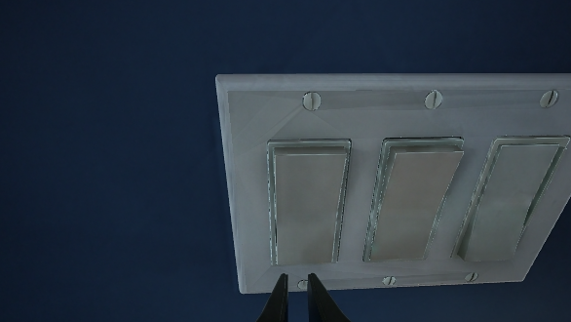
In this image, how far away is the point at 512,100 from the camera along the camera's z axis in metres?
0.100

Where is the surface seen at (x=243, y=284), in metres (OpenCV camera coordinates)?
(-0.022, 0.064, 0.137)

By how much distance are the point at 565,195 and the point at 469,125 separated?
0.067 metres

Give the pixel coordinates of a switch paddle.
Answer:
(298,194)

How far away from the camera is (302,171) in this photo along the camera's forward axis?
103 millimetres

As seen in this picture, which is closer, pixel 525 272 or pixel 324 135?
pixel 324 135

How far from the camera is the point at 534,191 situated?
0.384 ft

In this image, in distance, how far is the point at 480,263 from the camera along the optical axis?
138mm

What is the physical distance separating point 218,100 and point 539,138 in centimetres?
13.0

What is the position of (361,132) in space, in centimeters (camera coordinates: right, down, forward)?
(3.0, -1.1, 10.3)

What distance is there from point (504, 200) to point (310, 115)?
0.323 ft

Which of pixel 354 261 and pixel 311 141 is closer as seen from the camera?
pixel 311 141

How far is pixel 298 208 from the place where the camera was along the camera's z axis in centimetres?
11.4

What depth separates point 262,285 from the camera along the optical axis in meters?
0.138

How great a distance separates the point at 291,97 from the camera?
0.315 feet

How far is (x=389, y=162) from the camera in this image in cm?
10.7

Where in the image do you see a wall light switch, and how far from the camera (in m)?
(480,120), 0.103 m
